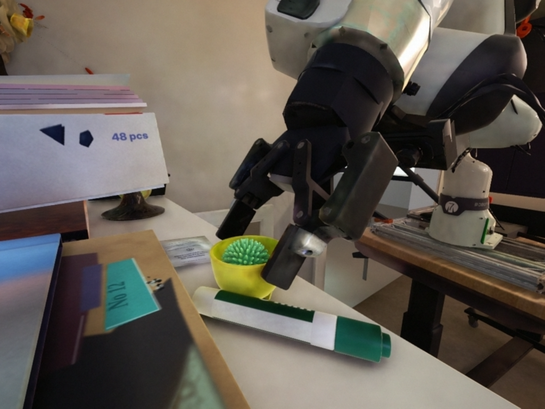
**Distance of the brown stand @ <127, 209> from the lens?**
38.2 centimetres

**Distance of the spot at <482, 358> from the lens?**
140.6 centimetres

**Distance of the spot at <383, 25> from the lens?**
16.2 centimetres

